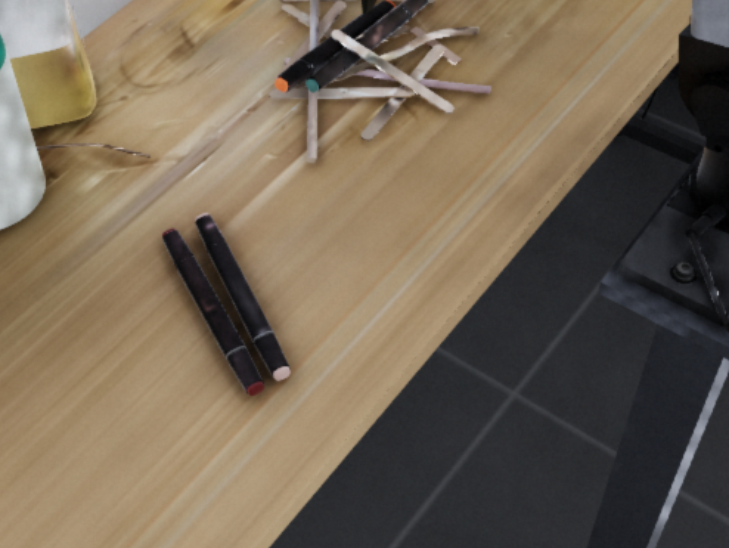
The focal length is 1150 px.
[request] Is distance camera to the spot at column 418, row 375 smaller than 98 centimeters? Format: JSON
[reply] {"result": false}
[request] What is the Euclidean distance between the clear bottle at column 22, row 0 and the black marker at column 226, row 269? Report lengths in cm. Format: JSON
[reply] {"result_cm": 24.0}
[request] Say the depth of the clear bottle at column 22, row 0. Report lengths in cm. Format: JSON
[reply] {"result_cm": 78.1}
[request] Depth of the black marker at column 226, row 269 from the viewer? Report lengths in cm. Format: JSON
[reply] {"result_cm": 77.1}
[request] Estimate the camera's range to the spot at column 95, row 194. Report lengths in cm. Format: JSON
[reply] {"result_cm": 83.5}
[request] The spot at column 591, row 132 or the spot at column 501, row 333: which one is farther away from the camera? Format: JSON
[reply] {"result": "spot at column 501, row 333"}
